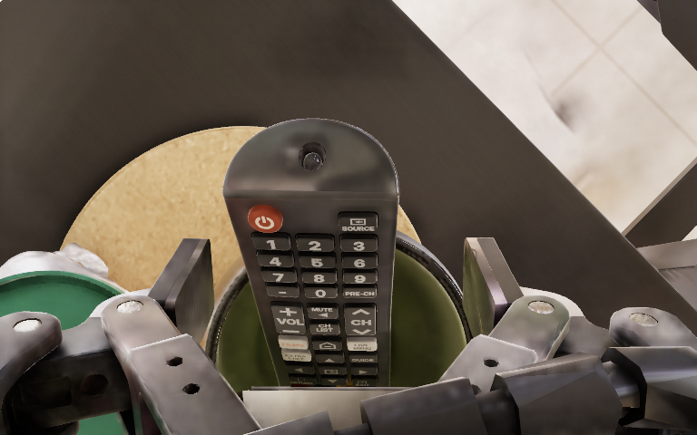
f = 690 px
The camera sees the spot at pixel 276,364 at a depth of 25.5cm.
From the camera's viewpoint, the farther of the spot at pixel 65,195 and the spot at pixel 271,296 is the spot at pixel 65,195.
Of the spot at pixel 318,164 and the spot at pixel 275,42, the lower depth value goes to the spot at pixel 318,164.
Out of the spot at pixel 221,316 and the black remote at 339,241, the one further from the camera is the spot at pixel 221,316.
